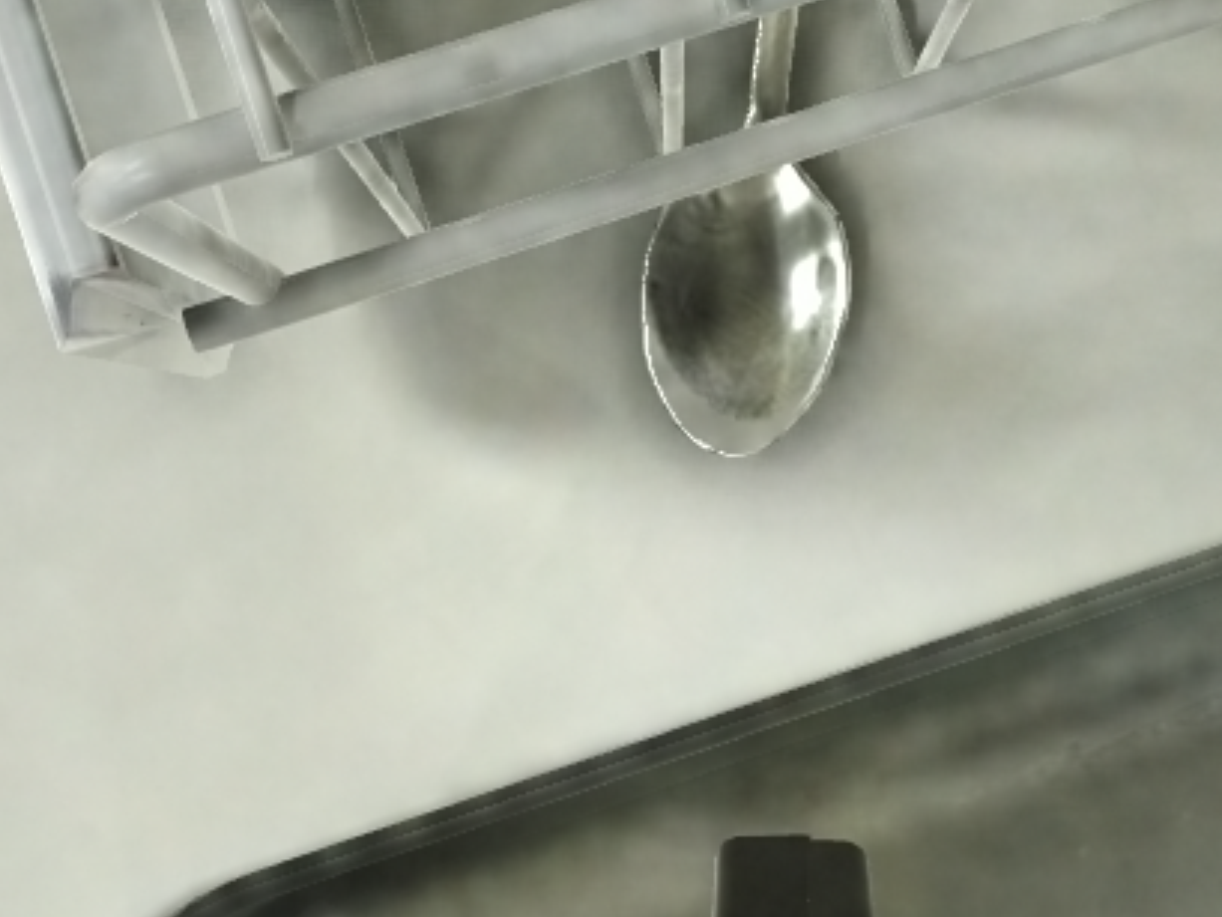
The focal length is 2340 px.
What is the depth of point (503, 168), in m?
0.411
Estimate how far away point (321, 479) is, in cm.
40.9
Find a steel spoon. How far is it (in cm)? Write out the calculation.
Position in the image: (751, 344)
Opposite edges: (644, 349), (850, 282)
Span in the image = √((850 − 644)² + (349 − 282)²) = 217 px
Actual span ≈ 3.7 cm
Depth = focal length × actual span ÷ span in the image = 2340 × 3.7 ÷ 217 = 39.9 cm
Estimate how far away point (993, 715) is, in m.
0.542
